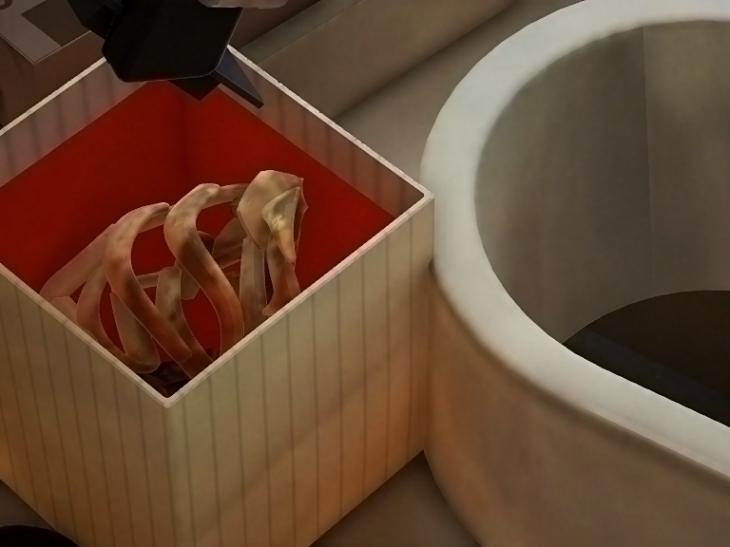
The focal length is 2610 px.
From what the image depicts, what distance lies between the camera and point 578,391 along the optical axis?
496mm

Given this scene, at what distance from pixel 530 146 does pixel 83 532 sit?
125 mm

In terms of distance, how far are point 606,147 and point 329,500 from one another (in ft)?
0.33

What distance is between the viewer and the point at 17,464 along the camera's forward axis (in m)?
0.55

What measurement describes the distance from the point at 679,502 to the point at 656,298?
2.387 feet

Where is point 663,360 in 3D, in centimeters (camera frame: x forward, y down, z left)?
(125.3, 4.2, -14.3)

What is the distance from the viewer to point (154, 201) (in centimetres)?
57.1

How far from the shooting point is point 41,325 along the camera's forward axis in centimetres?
49.2

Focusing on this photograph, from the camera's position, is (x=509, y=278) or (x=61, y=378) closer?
(x=61, y=378)

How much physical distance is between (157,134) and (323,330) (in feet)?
0.25

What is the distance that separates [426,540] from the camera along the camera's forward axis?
56.0cm

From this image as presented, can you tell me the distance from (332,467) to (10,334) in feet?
0.25

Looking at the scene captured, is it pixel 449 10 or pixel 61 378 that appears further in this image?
pixel 449 10

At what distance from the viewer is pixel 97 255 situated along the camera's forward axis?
544 millimetres

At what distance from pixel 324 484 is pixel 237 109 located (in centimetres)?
8.0

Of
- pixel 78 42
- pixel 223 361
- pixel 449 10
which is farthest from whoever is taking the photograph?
pixel 449 10

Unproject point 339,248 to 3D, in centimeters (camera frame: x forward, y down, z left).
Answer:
(54.3, -0.5, 0.5)

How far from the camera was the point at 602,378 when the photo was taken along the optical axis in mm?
498

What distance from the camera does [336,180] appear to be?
52.5 cm

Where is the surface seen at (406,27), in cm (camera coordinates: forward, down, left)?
(62.8, -5.9, -1.0)

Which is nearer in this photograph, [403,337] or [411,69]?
[403,337]

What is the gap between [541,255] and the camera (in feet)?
1.92

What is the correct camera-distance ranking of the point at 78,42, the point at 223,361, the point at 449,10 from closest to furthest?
the point at 223,361
the point at 78,42
the point at 449,10
